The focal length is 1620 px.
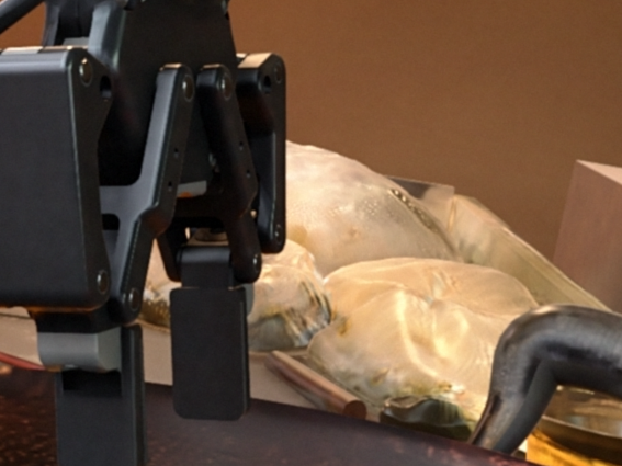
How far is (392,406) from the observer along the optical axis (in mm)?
1095

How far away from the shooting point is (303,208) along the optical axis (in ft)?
5.144

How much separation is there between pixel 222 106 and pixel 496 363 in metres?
0.334

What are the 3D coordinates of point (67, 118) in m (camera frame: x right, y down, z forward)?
(-0.053, -0.025, 0.353)

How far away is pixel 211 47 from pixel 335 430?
0.311m

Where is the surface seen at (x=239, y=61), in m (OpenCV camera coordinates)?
(-0.021, -0.050, 0.472)

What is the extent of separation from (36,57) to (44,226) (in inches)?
1.47

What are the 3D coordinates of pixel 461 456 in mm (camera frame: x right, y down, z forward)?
(65, 97, 699)

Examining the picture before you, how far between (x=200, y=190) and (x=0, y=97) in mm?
85

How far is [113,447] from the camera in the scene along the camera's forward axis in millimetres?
390

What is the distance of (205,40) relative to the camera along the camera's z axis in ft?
1.416

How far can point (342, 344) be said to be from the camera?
126.4 centimetres

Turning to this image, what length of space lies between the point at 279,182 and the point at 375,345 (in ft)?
2.505

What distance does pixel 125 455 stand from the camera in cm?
38.9

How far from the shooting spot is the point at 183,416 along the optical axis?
46.4 cm

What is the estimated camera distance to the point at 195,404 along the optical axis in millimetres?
463

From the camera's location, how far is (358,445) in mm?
709
